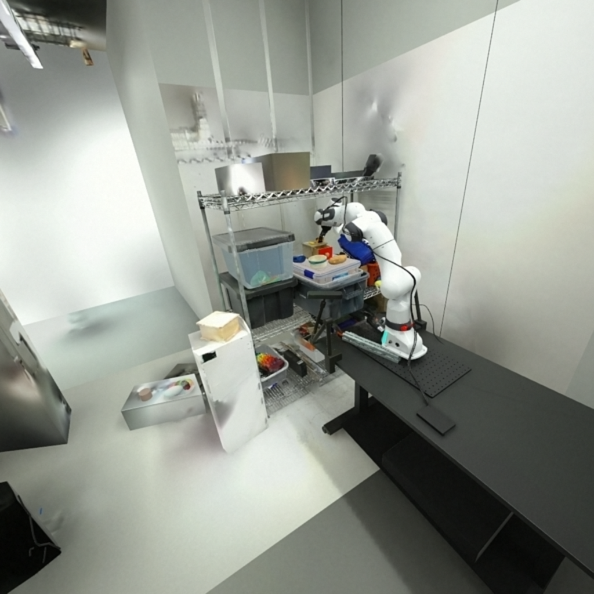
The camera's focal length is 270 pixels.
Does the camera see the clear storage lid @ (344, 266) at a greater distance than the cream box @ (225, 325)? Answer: yes
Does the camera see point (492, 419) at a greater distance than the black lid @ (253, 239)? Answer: no
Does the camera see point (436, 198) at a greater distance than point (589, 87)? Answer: yes
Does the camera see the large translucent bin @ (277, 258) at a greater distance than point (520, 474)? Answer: yes
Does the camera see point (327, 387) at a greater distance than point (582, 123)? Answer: yes
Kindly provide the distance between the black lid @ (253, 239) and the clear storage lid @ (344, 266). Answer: 0.62 m
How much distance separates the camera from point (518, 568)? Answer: 1.09 m
